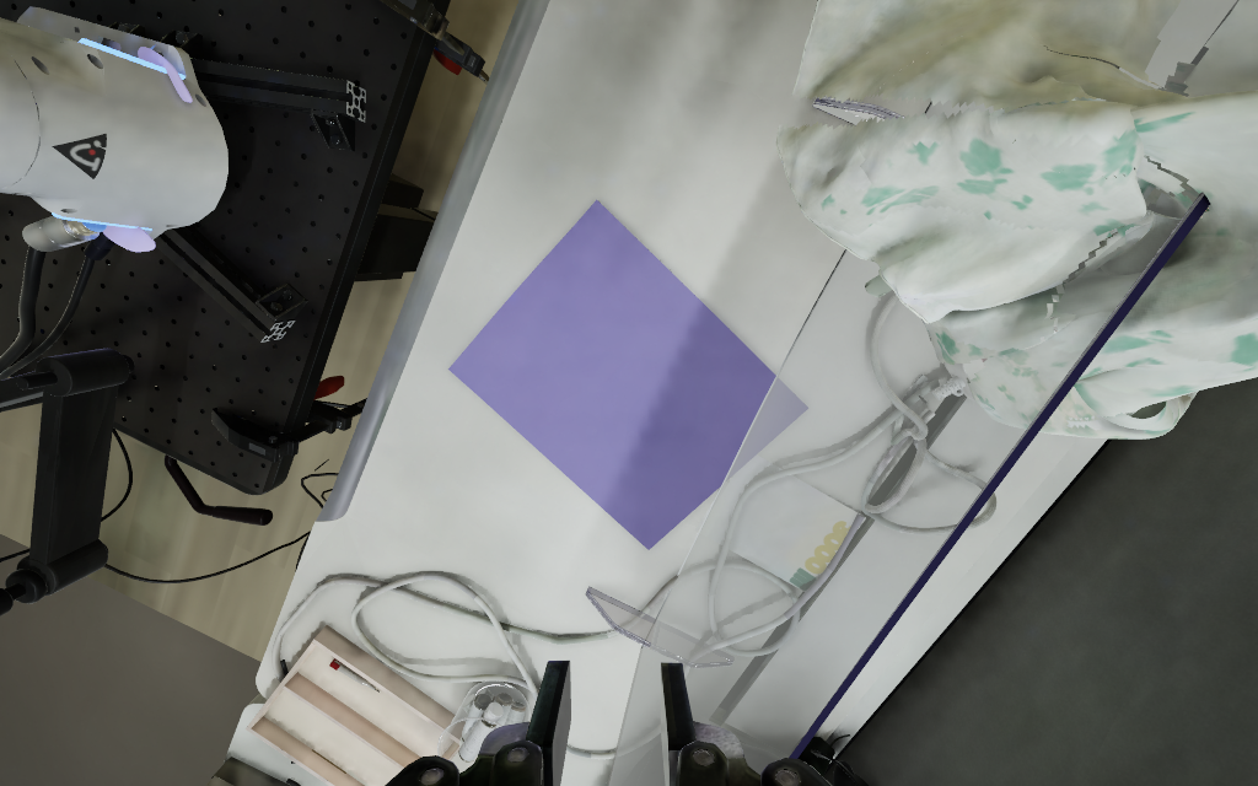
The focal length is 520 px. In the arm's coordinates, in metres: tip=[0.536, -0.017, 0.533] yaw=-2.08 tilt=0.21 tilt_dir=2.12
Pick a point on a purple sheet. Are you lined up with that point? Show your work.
Purple sheet: pixel (655, 423)
Going straight down, the gripper lands at: (664, 383)
Error right in the image ≈ -0.010 m
Error up in the image ≈ -0.048 m
Image right, in the arm's axes = (cos(yaw), sin(yaw)) = (cos(-2.08), sin(-2.08)) = (-0.487, -0.873)
Image up, in the arm's axes = (-sin(yaw), cos(yaw)) = (0.873, -0.487)
Move = error right × image right + error up × image up = -0.010 × (-0.487, -0.873) + (-0.048) × (0.873, -0.487) = (-0.037, 0.032) m
New position = tip + move = (0.536, -0.017) + (-0.037, 0.032) = (0.499, 0.015) m
Length of the move = √((-0.037)² + 0.032²) = 0.049 m
Lined up (within 0.02 m)? 0.049 ≥ 0.02, so no
